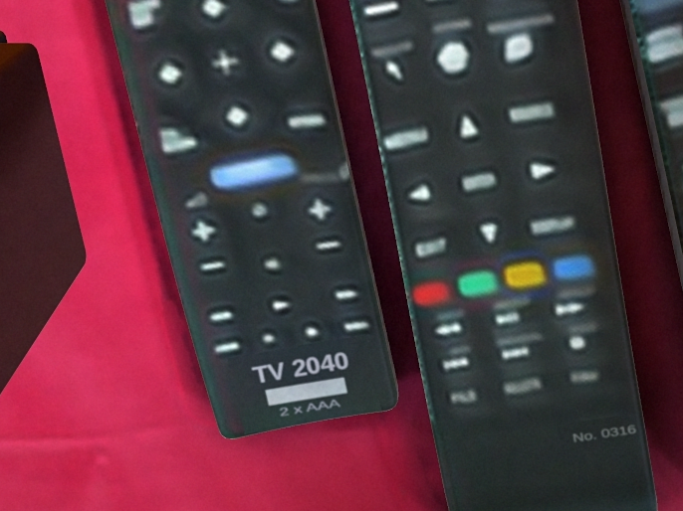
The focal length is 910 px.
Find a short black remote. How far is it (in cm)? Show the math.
Pixel: (280, 145)
Edges: (140, 143), (337, 100)
Size in pixels = √((337 − 140)² + (143 − 100)²) = 202 px
True size ≈ 4.3 cm
Distance = focal length × true size / size in pixels = 910 × 4.3 / 202 = 19.4 cm
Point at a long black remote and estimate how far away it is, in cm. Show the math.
Pixel: (527, 267)
Edges: (390, 206), (604, 172)
Size in pixels = √((604 − 390)² + (206 − 172)²) = 217 px
True size ≈ 4.5 cm
Distance = focal length × true size / size in pixels = 910 × 4.5 / 217 = 18.9 cm
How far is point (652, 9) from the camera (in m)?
0.182
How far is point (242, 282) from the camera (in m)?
0.201
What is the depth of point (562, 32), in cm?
18.3
